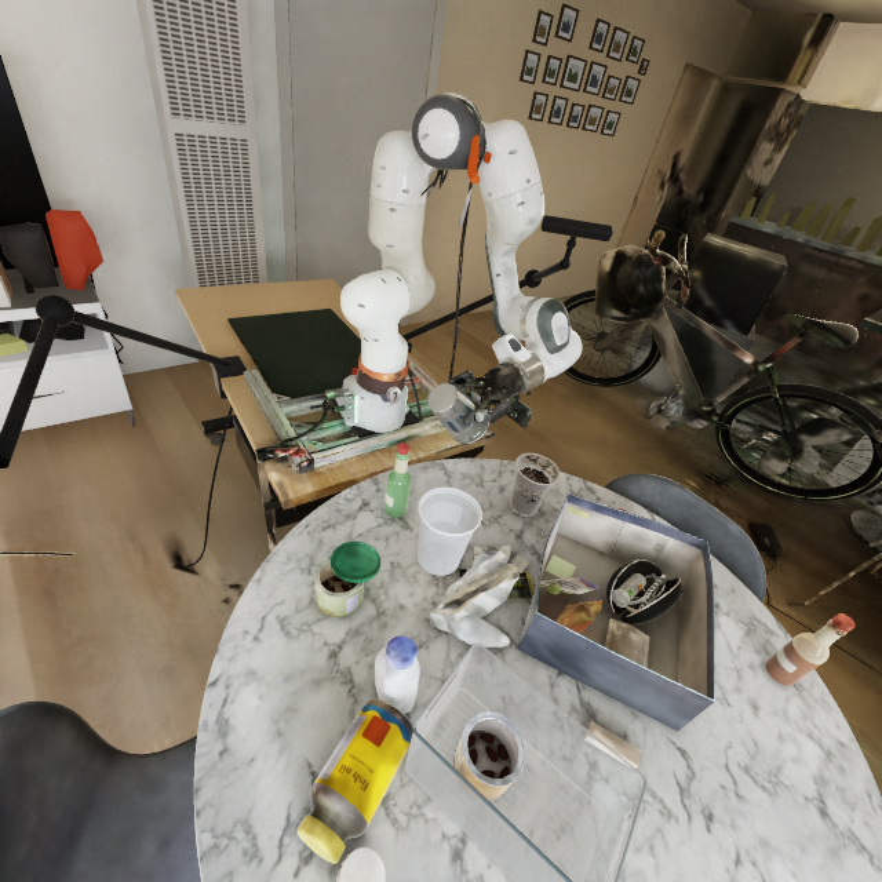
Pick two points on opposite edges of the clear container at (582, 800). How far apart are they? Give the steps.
Actual size ≈ 18.7 cm
Edge pixels: (478, 846), (577, 722)
Apparent size = √((577 − 478)² + (846 − 722)²) = 159 px
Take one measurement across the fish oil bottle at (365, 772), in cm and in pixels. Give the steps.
Actual size ≈ 7.9 cm
Edge pixels: (332, 755), (389, 785)
Apparent size = √((389 − 332)² + (785 − 755)²) = 64 px
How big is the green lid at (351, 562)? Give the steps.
Actual size ≈ 8.3 cm
Edge pixels: (330, 562), (380, 562)
Apparent size = 380 − 330 = 50 px
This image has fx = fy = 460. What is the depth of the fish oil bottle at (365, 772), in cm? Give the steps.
Depth = focal length × actual size ÷ apparent size = 460 × 7.9 ÷ 64 = 56.8 cm
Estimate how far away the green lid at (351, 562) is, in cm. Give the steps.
Depth = focal length × actual size ÷ apparent size = 460 × 8.3 ÷ 50 = 76.4 cm
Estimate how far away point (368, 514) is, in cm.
96.0
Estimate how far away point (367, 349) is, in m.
1.042
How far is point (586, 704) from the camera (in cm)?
72.1
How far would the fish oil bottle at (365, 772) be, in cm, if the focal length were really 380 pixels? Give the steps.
Depth = focal length × actual size ÷ apparent size = 380 × 7.9 ÷ 64 = 46.9 cm
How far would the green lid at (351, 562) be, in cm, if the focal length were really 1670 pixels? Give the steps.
Depth = focal length × actual size ÷ apparent size = 1670 × 8.3 ÷ 50 = 277.2 cm
